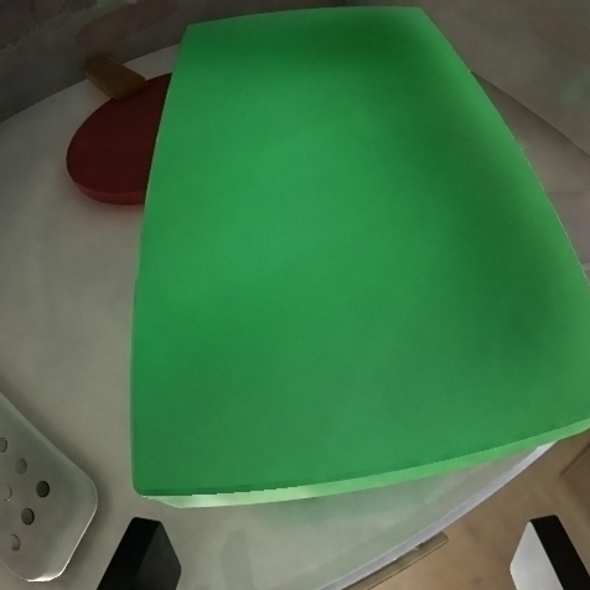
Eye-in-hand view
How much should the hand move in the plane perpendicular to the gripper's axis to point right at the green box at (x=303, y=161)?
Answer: 0.4 in to the left; 3.4 in up
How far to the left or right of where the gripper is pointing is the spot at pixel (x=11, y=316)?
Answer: 6.6 in to the left
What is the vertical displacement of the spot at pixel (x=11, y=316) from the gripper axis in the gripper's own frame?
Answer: 1.0 in up
